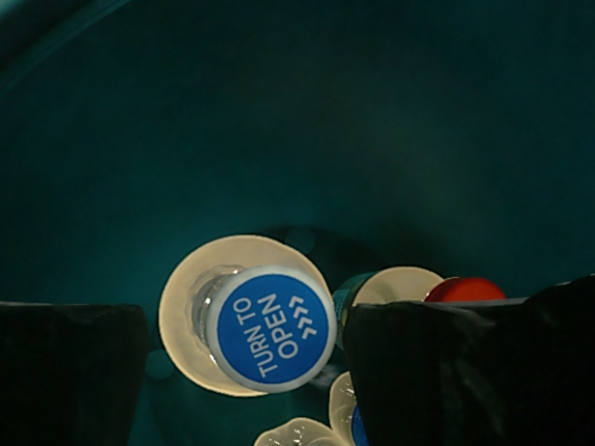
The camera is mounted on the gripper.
Calculate the distance from the point at 56,96 to the point at 427,47. [cm] Roughly is fine. Just the number.
9
From where this photo was taken, how far away is the point at 110,288 in cm? Roughly is fine. Just the number.
16
Depth estimate for the point at 120,368, please. [cm] Roughly is fine. Just the number.
8
how far away is the point at 370,127 from the camera in this shot
[cm] Roughly is fine. Just the number.
16
is the point at 73,286 more distant from the lens than the point at 56,96
Reply YES or NO.
YES.
Who's farther from the camera here, the point at 218,36 or the point at 427,47?
point at 427,47
How far is the point at 370,127 away from the point at 218,36 in cm? Roughly is fine. Just the number.
9
How far would I have to move to get from the point at 110,288 to the point at 120,368 in a straight line in cm? Roughly is fine. Just the number.
9
